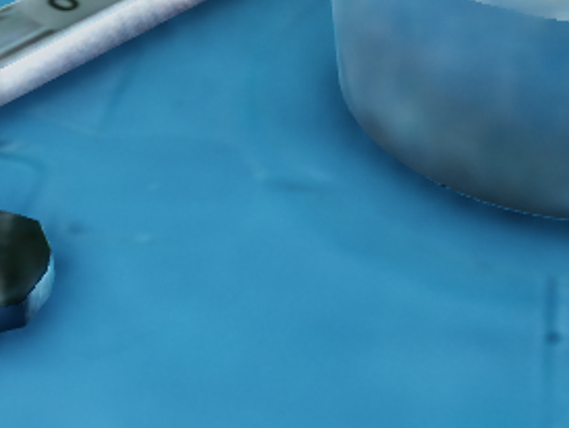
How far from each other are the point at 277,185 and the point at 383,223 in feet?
0.07

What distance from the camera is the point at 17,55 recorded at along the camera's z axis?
0.26 m

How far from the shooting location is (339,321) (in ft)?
0.72

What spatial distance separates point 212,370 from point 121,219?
4.2 cm

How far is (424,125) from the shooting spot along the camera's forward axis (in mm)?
238

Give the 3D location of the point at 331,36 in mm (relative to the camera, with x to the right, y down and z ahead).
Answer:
(10, -39, 289)

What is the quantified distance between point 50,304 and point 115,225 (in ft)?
0.07

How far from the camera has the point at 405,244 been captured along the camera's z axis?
0.23 metres

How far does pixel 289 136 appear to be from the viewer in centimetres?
26.0

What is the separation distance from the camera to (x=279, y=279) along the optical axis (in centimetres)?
22.7

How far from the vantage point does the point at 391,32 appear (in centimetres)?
23.1

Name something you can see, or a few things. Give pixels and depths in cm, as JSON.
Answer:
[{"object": "white bowl", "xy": [503, 42], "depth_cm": 21.5}]

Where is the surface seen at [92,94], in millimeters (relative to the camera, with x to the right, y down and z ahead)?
(-39, -24, 270)

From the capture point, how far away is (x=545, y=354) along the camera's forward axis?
0.21 meters
